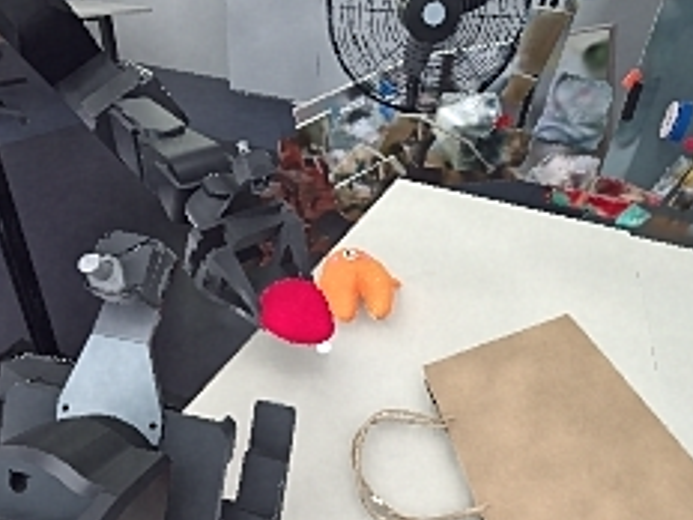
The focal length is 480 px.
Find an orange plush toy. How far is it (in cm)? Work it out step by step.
Location: (342, 276)
Endpoints: (322, 272), (390, 306)
Apparent size = sqrt((390 - 322)^2 + (306 - 272)^2) = 76 px
Actual size: about 8.9 cm
Distance = focal length * actual size / apparent size = 480 * 8.9 / 76 = 56.2 cm
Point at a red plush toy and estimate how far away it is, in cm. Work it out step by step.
Location: (297, 315)
Endpoints: (260, 297), (334, 324)
Apparent size = sqrt((334 - 260)^2 + (324 - 297)^2) = 79 px
Actual size: about 6.9 cm
Distance = focal length * actual size / apparent size = 480 * 6.9 / 79 = 41.9 cm
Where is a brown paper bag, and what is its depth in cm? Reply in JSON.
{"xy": [575, 497], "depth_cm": 33.3}
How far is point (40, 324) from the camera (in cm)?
125.0
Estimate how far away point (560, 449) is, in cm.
36.1
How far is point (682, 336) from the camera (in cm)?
56.6
